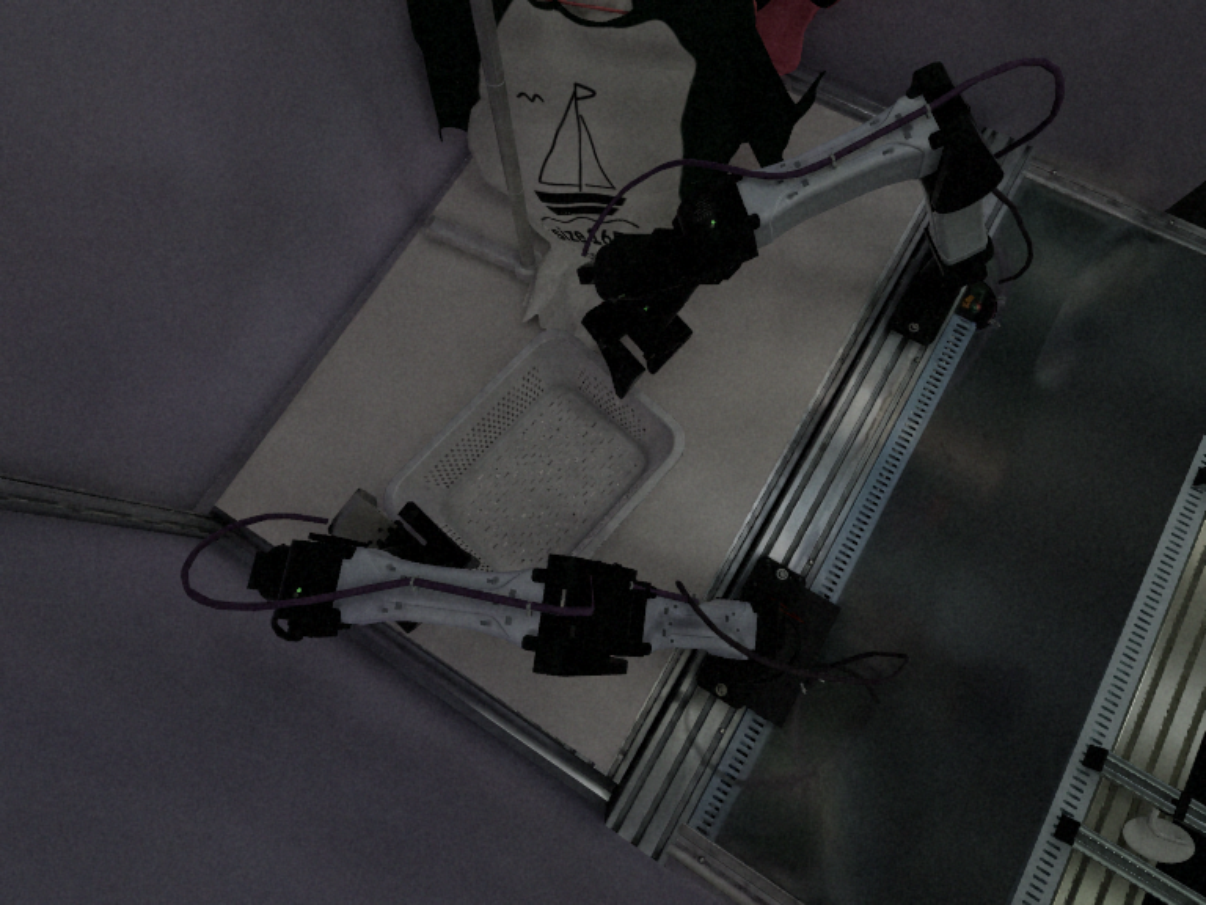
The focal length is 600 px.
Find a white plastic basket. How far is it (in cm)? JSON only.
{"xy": [669, 445], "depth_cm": 81.1}
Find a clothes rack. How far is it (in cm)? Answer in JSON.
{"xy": [492, 63], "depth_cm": 63.4}
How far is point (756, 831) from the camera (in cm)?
77.7
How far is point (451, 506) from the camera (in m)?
0.90
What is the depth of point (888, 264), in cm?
98.0
